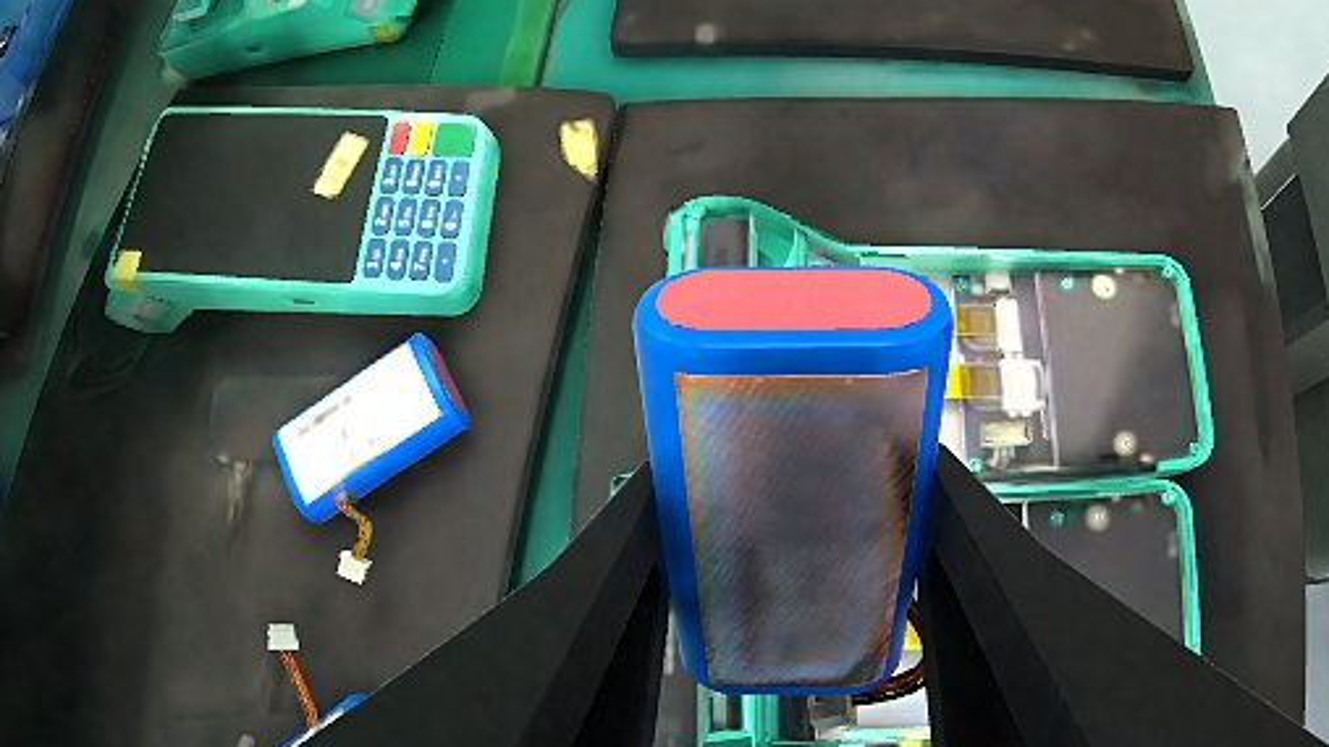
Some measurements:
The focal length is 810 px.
The distance separating the teal payment terminal near (326, 247) and the blue battery near (751, 465) is roughly twenty-two centimetres.
The width of the blue battery near (751, 465) is three centimetres.
